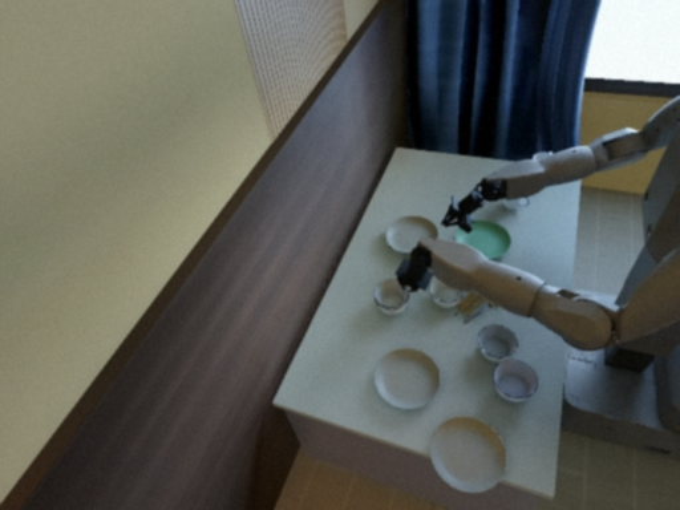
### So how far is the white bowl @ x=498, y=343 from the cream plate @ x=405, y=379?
31 centimeters

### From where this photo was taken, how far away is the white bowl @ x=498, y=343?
143 centimeters

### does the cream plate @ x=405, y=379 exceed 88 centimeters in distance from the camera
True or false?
true

